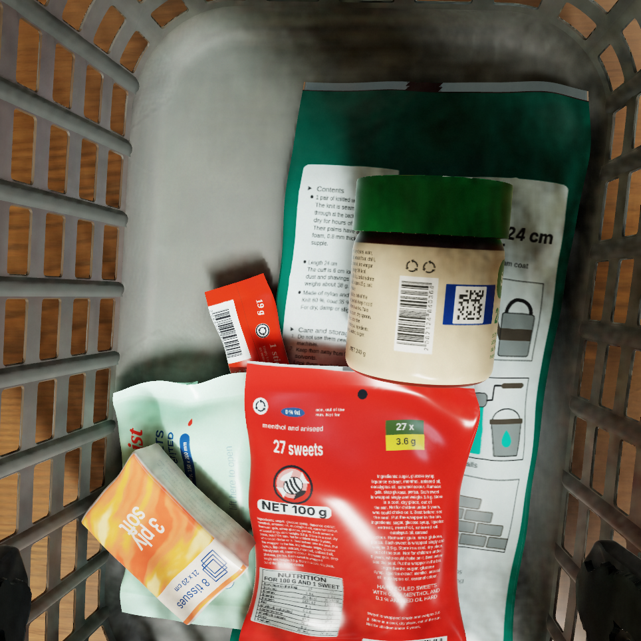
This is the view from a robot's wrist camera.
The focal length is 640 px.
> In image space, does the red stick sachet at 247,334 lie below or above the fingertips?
The red stick sachet at 247,334 appears above the fingertips in the picture.
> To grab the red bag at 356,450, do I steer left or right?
For alignment with the red bag at 356,450, the direction of travel is right.
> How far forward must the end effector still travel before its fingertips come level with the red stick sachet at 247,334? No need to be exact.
To be level with the red stick sachet at 247,334, the gripper must still advance 21 centimeters.
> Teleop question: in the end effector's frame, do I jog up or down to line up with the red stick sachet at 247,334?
In the end effector's frame, the vertical direction toward the red stick sachet at 247,334 is down.
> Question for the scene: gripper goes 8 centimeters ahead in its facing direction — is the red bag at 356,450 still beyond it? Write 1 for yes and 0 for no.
1
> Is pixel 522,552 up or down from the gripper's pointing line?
To aim directly at pixel 522,552, the end effector must shift, in its own frame, down.
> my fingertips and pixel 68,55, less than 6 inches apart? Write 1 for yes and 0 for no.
0
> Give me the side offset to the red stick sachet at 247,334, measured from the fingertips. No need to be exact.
The side-to-side move that centers the gripper on the red stick sachet at 247,334 is 3 centimeters left.
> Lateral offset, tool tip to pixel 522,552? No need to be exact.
For the fingers to line up with pixel 522,552, the hand should shift 11 centimeters right.
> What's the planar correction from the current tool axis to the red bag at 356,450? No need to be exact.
The alignment correction needed for the red bag at 356,450 in the gripper's frame is 2 centimeters right and 11 centimeters down.
